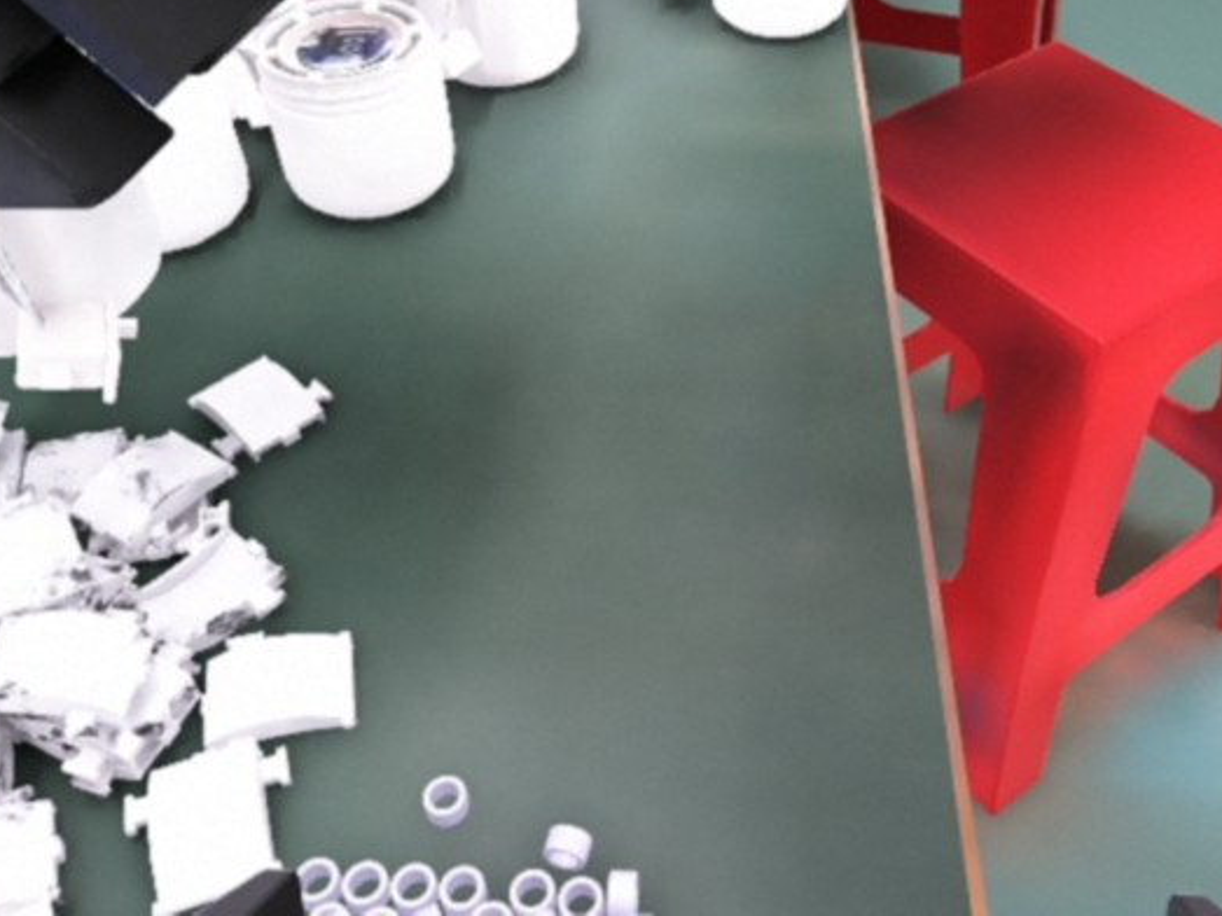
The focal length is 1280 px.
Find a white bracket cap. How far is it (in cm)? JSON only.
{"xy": [227, 809], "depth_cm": 24.7}
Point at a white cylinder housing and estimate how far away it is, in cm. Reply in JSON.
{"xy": [328, 103], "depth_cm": 36.5}
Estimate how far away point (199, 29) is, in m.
0.18
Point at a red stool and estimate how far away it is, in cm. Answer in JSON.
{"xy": [1064, 216], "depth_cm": 89.2}
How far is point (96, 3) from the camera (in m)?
0.17
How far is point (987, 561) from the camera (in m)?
0.96
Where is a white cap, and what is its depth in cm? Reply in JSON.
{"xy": [167, 473], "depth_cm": 30.0}
